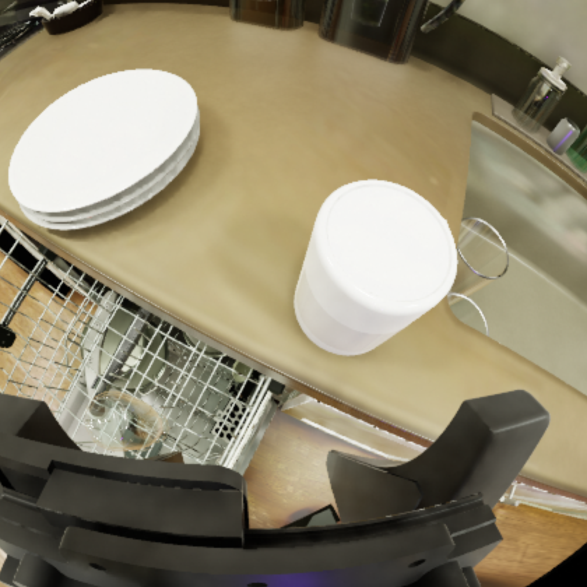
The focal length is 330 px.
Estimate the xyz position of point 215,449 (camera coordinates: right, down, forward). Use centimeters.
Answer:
(-21.2, 43.9, 82.8)

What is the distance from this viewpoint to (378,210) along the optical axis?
163 millimetres

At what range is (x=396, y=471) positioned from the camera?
82 millimetres

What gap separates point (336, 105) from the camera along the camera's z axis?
0.343 meters

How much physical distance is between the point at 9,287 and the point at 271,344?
155.3 cm

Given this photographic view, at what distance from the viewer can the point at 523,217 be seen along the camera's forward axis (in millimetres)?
509

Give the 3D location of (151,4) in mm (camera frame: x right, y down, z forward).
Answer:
(-298, -644, 472)

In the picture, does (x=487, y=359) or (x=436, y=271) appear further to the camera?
(x=487, y=359)

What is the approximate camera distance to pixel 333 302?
0.533 ft

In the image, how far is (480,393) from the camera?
0.760ft

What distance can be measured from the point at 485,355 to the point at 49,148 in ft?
1.513

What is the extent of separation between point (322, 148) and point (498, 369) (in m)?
0.267

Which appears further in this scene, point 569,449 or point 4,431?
point 569,449

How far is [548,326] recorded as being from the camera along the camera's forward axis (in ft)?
1.782

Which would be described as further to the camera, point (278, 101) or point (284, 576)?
point (278, 101)

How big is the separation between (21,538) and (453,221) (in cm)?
35.1

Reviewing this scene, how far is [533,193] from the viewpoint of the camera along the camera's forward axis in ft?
1.500
